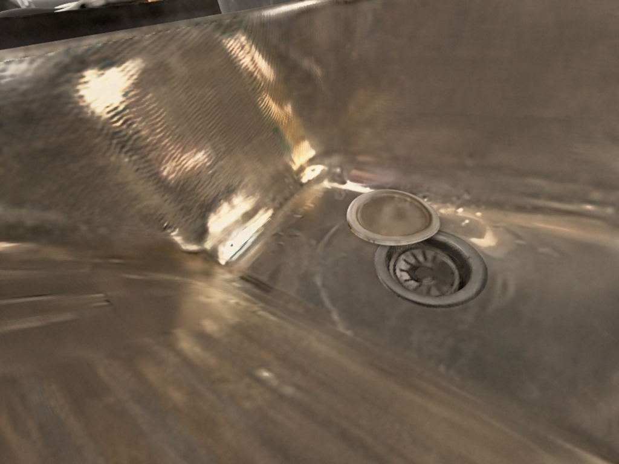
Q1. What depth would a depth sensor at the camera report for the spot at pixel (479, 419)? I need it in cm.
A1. 13.6 cm

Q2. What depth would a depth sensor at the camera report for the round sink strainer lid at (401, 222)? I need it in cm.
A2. 28.2 cm

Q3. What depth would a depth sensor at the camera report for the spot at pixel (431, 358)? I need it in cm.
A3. 18.1 cm

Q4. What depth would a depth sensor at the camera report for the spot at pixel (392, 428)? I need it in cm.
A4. 11.1 cm

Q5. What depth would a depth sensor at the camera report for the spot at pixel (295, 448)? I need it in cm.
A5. 8.8 cm

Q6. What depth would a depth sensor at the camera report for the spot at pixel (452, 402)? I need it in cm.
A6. 14.5 cm

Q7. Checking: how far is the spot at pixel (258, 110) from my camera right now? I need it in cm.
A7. 29.8 cm

